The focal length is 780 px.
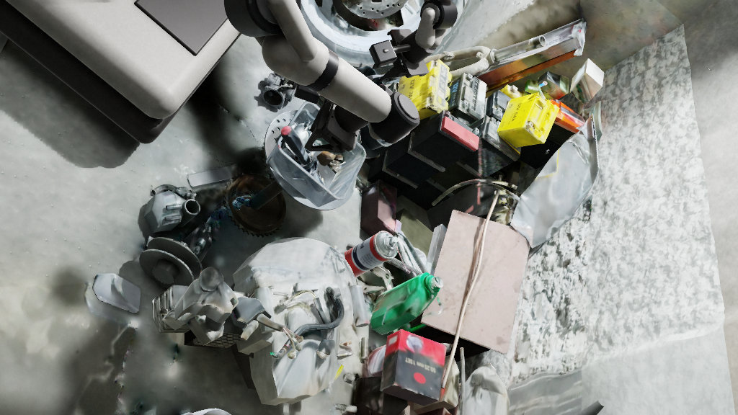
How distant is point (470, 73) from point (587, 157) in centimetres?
33.9

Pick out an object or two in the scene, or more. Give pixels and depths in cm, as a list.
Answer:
- brown toothed disc (257,210): 172.2 cm
- green bottle (416,297): 171.0 cm
- dark box (372,201): 189.7 cm
- yellow battery (519,130): 177.4 cm
- grey plastic sheet (568,181): 184.7 cm

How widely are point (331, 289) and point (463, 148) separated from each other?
51.8 cm

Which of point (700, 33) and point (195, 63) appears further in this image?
point (700, 33)

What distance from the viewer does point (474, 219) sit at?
191.0 cm

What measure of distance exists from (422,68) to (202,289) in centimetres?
63.9

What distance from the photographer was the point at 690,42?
1.77 meters

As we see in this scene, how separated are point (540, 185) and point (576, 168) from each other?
106mm

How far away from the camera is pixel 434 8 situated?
1486 mm

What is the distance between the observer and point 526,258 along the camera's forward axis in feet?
6.14

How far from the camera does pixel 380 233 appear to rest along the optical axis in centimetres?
167.6

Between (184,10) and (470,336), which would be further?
(470,336)

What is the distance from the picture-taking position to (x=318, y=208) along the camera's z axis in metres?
1.52

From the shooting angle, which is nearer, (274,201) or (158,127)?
(158,127)

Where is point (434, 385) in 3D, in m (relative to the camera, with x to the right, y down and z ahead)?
(0.140, 0.376, 1.648)

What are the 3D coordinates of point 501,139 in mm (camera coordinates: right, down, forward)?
(310, -160, 1826)

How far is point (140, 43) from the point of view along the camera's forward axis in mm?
1458

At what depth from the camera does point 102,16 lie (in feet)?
4.69
